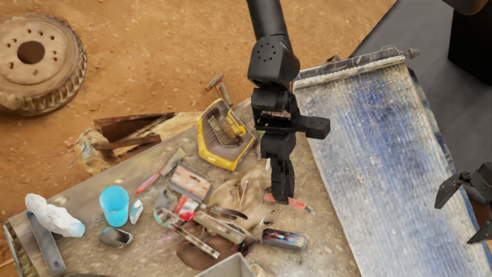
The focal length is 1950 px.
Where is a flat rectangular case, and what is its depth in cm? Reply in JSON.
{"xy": [195, 182], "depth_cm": 457.7}
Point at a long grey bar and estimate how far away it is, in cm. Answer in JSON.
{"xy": [50, 261], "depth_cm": 449.3}
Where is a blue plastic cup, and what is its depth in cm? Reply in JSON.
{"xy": [113, 204], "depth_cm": 456.9}
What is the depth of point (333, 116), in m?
4.637
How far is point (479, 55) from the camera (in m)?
5.051
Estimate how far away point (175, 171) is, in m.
4.580
